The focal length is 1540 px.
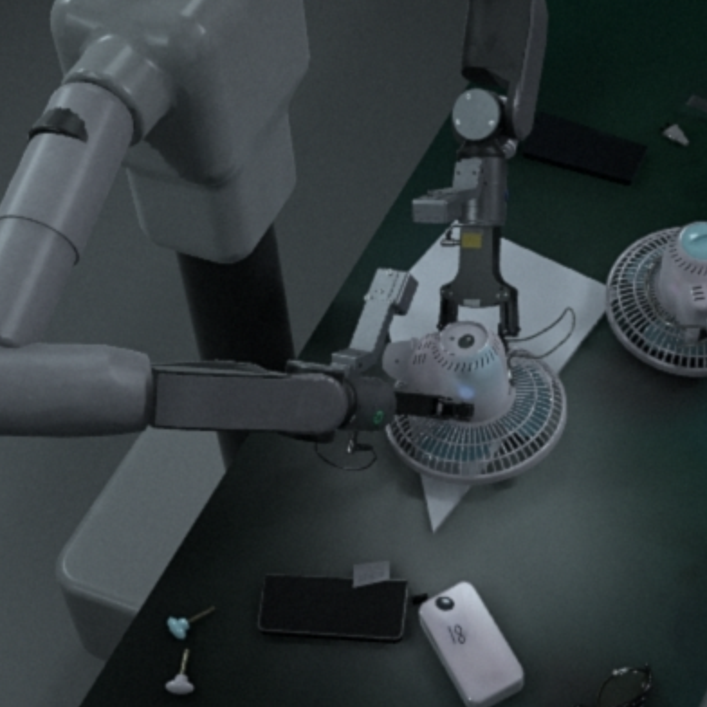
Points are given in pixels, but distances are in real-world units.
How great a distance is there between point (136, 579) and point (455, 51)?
1.695m

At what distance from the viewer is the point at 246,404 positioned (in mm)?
1456

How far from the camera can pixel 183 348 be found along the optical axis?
298.2 cm

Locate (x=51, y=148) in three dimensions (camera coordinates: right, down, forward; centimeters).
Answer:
(-29.3, -19.9, 149.2)

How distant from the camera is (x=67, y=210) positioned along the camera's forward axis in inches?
57.93

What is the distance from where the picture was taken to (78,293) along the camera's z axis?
310.9 centimetres

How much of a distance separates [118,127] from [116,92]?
0.120 feet

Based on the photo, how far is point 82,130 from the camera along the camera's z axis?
1503 millimetres

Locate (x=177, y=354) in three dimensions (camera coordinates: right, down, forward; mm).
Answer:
(-339, 2, 2973)

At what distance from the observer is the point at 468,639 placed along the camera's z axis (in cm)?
162.0

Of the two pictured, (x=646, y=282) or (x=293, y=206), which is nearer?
(x=646, y=282)

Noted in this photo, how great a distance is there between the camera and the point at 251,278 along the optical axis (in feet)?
6.311

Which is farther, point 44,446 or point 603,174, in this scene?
point 44,446

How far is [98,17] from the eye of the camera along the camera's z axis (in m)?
1.584

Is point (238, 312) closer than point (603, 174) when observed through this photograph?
Yes

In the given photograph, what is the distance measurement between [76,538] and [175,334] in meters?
0.708

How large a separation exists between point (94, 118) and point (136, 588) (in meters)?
0.991
